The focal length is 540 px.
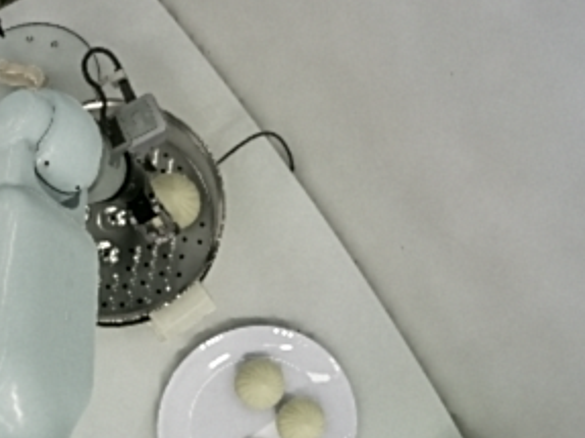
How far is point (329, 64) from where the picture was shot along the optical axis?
0.682 m

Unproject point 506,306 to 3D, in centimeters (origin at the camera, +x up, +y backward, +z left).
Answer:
(-10.2, -63.1, -26.7)

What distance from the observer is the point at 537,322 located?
591 millimetres

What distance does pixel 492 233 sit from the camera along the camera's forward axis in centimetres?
59.0

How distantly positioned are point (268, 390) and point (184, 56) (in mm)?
607

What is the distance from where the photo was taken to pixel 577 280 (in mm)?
501

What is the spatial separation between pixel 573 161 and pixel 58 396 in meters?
0.448

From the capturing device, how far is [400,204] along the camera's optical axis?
2.388ft

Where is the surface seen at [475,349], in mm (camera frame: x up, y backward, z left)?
(-181, -741, -270)

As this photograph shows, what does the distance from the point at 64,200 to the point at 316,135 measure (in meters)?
0.474

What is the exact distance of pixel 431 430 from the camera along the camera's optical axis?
2.864 ft

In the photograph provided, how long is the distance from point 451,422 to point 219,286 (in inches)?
18.66

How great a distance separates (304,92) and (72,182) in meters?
0.451

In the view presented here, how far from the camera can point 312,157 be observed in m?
0.874

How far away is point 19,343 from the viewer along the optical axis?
0.284 metres

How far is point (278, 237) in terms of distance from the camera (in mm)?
902

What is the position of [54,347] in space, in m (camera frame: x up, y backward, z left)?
(-0.082, -0.311, 0.149)

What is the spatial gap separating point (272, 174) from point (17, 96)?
58.2cm
